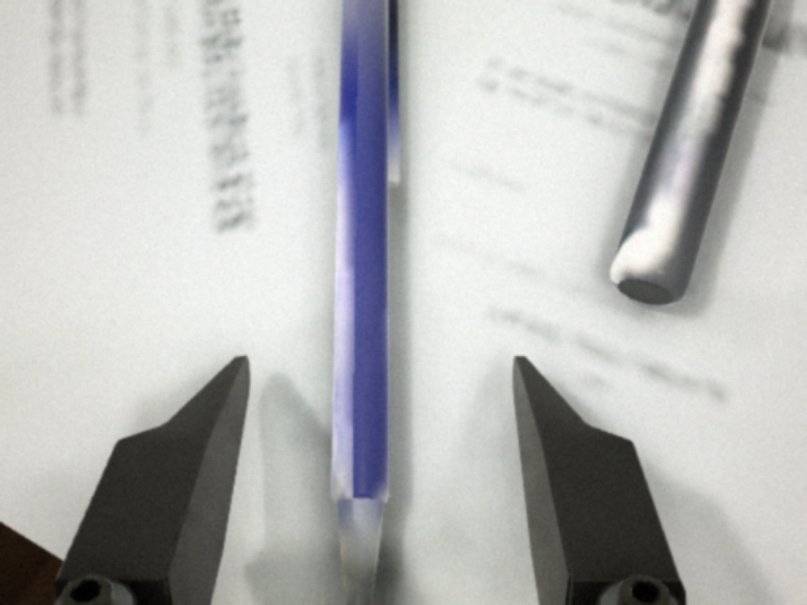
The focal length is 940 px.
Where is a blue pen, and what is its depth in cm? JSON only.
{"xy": [369, 81], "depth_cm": 17.7}
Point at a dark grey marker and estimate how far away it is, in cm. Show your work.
Pixel: (697, 103)
Opposite edges: (652, 135), (726, 157)
Span in the image = sqrt((726 - 652)**2 + (157 - 135)**2) = 77 px
True span ~ 1.4 cm
Depth = focal length * true span / span in the image = 940 * 1.4 / 77 = 17.1 cm
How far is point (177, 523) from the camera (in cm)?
11.2
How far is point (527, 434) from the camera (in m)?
0.142
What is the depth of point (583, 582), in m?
0.104
